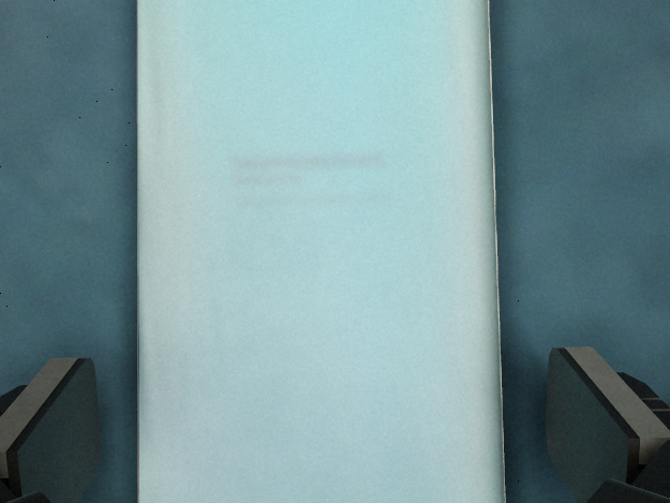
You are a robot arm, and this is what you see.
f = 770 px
The distance between the lens and the spot at (592, 84) is 16.3 cm.
The camera's distance to the spot at (65, 87) comes out to 16.0 cm.
The camera's distance to the spot at (18, 275) comes out to 16.0 cm.
The direct distance between the spot at (396, 206) and the spot at (592, 84) works out to 5.1 cm.
